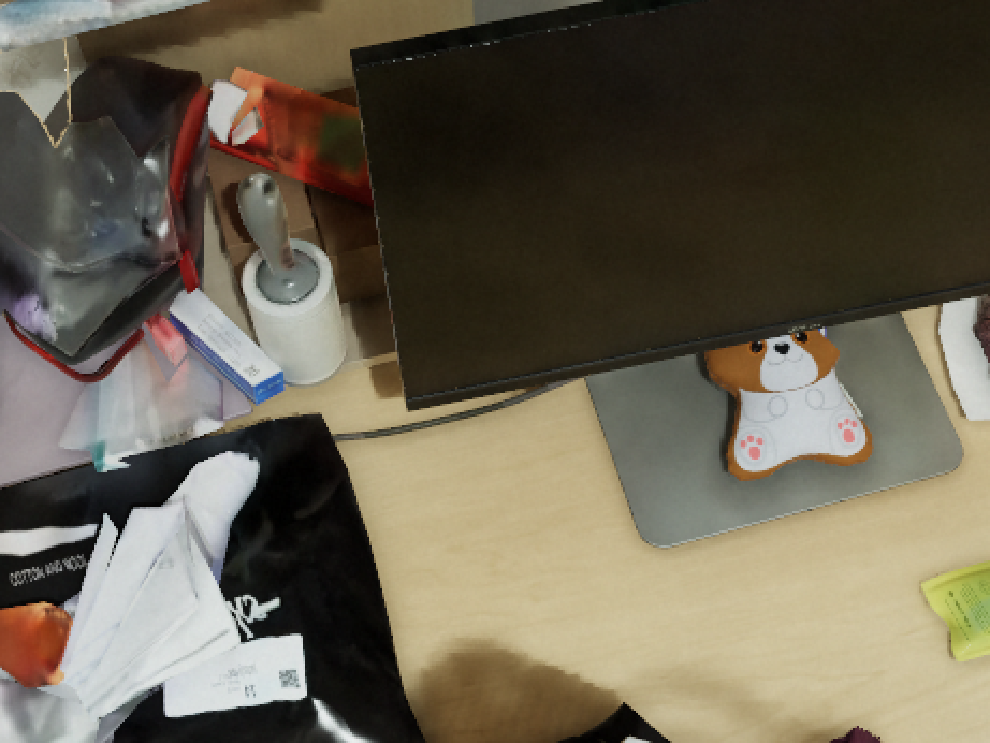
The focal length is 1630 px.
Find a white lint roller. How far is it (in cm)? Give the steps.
Location: (282, 312)
Opposite edges: (243, 290), (331, 268)
Size in pixels = √((331 - 243)² + (290 - 268)²) = 91 px
Real size ≈ 6.5 cm
Distance from the camera = focal length · real size / size in pixels = 1630 · 6.5 / 91 = 116.4 cm
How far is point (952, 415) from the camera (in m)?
1.219
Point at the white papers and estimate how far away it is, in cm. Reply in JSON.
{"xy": [151, 606], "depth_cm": 109.1}
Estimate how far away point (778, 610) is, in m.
1.157
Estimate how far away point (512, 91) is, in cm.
80.5
